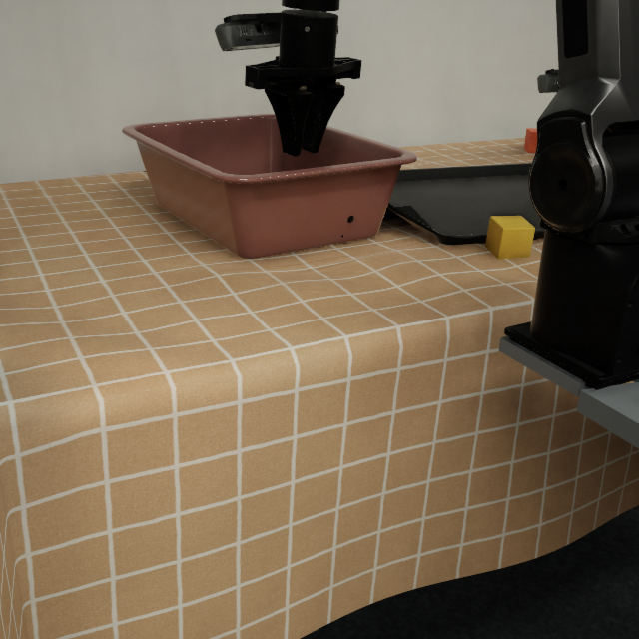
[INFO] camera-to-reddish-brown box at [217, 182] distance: 723 mm
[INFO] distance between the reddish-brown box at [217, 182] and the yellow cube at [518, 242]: 301 mm
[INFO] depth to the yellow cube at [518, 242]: 765 mm
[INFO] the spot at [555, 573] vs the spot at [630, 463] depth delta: 596 mm
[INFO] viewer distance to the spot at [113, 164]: 1049 mm
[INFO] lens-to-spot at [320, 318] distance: 628 mm
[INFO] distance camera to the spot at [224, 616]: 598 mm
